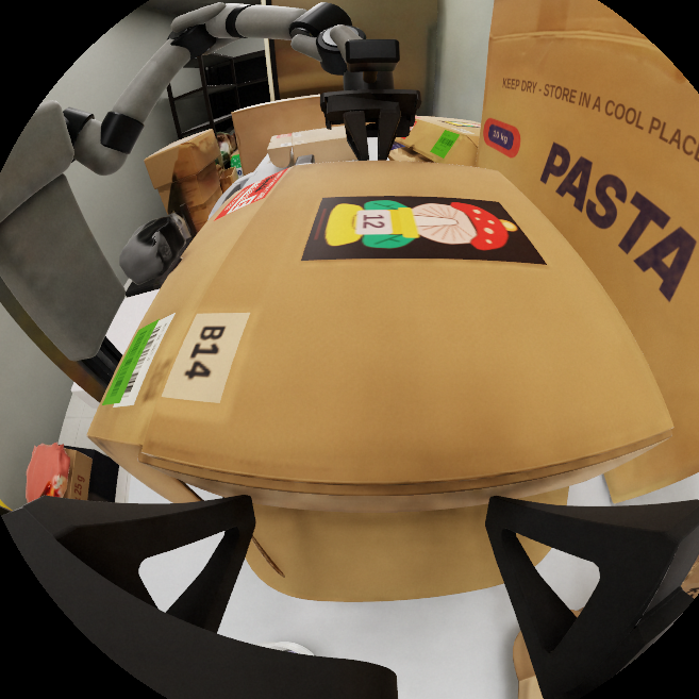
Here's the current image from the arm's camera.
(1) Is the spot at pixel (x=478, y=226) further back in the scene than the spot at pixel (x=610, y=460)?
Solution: Yes
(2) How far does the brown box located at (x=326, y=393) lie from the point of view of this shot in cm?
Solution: It's about 8.4 centimeters away.
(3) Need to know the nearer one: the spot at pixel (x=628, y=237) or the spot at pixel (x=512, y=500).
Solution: The spot at pixel (x=512, y=500), it seems.
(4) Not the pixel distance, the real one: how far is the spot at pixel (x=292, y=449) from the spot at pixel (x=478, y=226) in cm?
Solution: 14.9 centimeters
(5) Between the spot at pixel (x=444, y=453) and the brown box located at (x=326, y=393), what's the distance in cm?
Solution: They're about 3.8 centimeters apart.
